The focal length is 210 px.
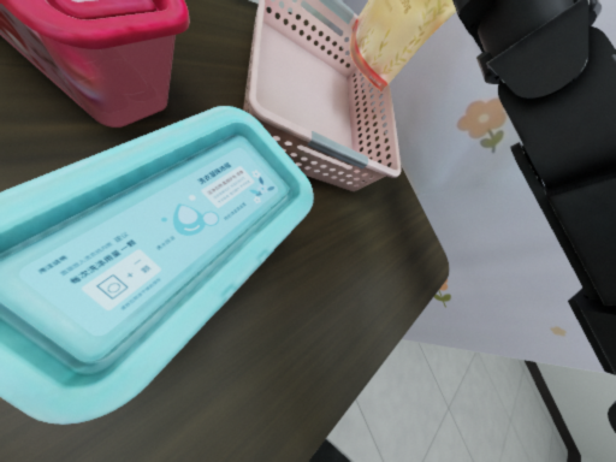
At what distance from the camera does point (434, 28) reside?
0.798 ft

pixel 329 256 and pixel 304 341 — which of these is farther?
pixel 329 256

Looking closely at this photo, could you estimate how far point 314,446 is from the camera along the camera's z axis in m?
0.219

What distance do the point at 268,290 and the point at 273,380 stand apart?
8.9cm

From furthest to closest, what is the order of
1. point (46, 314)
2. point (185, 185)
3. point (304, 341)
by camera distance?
point (304, 341) → point (185, 185) → point (46, 314)

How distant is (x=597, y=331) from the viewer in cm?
18.2

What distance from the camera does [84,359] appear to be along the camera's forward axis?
0.092 m

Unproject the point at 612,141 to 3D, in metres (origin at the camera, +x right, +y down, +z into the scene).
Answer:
(0.211, -0.062, 0.147)

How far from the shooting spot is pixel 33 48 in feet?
0.507

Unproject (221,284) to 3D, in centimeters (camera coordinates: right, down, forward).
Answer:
(-5.0, 3.1, 12.3)

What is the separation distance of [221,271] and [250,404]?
15.9cm

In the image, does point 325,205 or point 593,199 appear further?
point 325,205

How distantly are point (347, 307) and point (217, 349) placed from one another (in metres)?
0.163

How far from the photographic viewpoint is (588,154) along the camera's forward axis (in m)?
0.156

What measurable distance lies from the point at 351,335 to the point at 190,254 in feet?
0.769

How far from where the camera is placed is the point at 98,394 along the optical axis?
8.8cm

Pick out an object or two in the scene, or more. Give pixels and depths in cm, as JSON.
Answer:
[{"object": "turquoise plastic lidded box", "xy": [106, 218], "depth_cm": 10.8}, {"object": "pink basket", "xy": [278, 76], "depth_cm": 33.7}]

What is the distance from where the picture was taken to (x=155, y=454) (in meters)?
0.161
